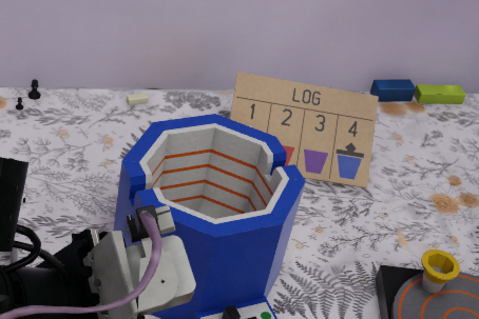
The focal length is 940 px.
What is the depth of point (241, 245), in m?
0.960
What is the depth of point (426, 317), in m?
1.061
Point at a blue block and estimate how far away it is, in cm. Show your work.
Position in the image: (393, 94)
Edge pixels: (370, 90), (414, 90)
Apparent size = 414 - 370 = 44 px
Actual size ≈ 6.7 cm
Distance = focal length * actual size / apparent size = 940 * 6.7 / 44 = 143.1 cm
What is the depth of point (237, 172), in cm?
109.3
